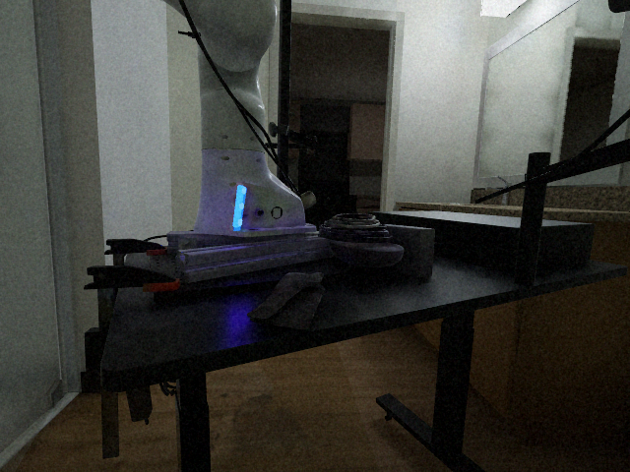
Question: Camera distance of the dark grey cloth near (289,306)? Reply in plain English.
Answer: Maybe 0.37 meters.

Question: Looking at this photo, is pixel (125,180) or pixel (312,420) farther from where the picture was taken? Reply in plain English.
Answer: Pixel (125,180) is the more distant one.

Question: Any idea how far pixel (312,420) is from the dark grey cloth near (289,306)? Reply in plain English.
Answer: approx 1.10 meters

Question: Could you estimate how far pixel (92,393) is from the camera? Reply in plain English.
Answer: 1.39 meters or so.

